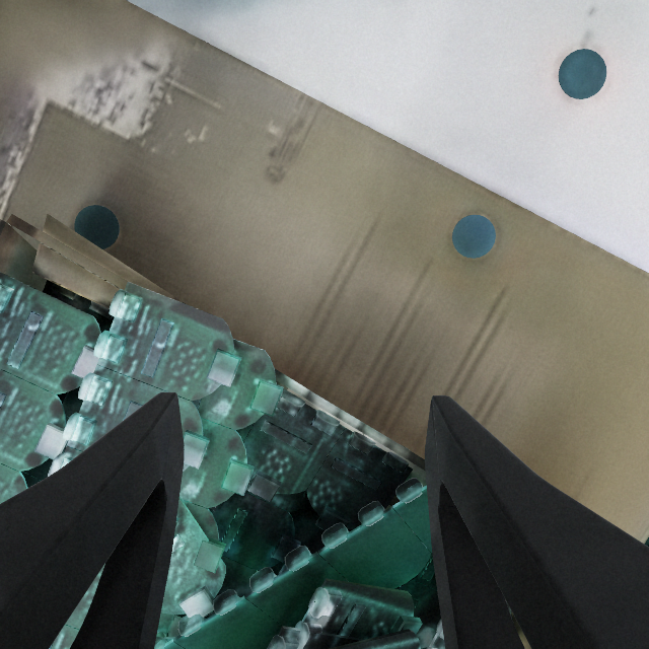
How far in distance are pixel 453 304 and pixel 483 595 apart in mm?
192

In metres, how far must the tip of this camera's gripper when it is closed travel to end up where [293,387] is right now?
0.104

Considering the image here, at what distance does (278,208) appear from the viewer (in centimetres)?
27.8

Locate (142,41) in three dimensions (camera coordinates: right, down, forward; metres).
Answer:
(-0.068, -0.106, 0.266)

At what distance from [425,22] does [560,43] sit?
51 mm

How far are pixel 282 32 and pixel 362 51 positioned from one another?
3.0 cm

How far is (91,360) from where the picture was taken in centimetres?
21.6

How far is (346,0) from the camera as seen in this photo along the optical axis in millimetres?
261

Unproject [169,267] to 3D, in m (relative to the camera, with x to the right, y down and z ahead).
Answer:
(-0.062, -0.023, 0.283)

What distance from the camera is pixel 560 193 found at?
0.902 feet

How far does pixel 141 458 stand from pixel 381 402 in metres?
0.206

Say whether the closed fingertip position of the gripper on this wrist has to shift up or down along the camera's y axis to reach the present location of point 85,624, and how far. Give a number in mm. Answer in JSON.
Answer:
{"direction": "down", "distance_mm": 25}

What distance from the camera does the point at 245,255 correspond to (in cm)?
28.2

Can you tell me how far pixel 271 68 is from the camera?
0.266 m

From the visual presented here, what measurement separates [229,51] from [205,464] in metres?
0.152

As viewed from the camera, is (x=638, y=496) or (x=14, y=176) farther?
(x=638, y=496)

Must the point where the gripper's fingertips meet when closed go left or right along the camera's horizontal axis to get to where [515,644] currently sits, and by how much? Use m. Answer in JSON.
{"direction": "right", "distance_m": 0.030}

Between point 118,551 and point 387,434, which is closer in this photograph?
point 118,551

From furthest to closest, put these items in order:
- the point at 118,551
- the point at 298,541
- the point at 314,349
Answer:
the point at 314,349 > the point at 298,541 > the point at 118,551

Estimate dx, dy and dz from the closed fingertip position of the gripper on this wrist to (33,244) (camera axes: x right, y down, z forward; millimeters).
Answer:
(-92, -43, 111)

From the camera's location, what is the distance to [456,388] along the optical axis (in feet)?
0.961

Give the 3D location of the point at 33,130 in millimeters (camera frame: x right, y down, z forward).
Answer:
(-111, -75, 272)

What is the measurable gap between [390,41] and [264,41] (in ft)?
0.155

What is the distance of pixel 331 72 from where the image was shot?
0.266 metres

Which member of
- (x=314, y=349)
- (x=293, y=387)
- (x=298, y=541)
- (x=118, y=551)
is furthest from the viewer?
(x=314, y=349)

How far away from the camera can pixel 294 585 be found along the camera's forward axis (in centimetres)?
22.4

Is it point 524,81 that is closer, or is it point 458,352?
point 524,81
